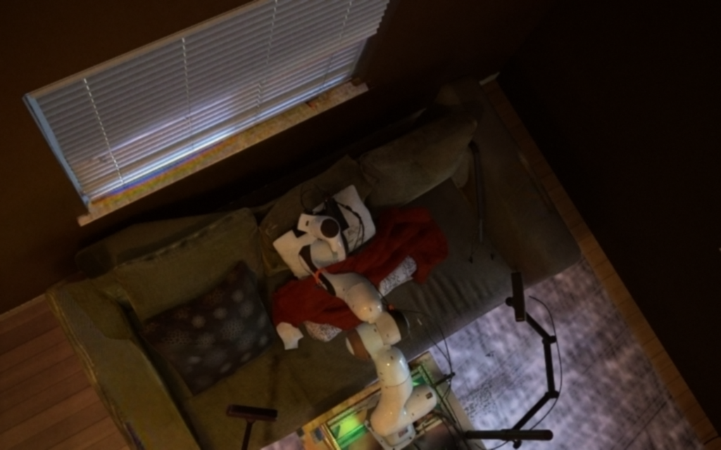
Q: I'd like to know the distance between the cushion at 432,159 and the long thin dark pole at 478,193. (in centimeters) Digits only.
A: 32
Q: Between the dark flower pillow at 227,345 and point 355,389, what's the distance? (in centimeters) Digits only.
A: 62
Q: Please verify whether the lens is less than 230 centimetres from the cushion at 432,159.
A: no
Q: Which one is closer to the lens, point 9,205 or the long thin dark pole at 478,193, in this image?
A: point 9,205
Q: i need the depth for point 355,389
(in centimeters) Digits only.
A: 340
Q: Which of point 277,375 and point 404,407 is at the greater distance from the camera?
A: point 277,375
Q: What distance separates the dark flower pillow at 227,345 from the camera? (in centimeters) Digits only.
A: 318
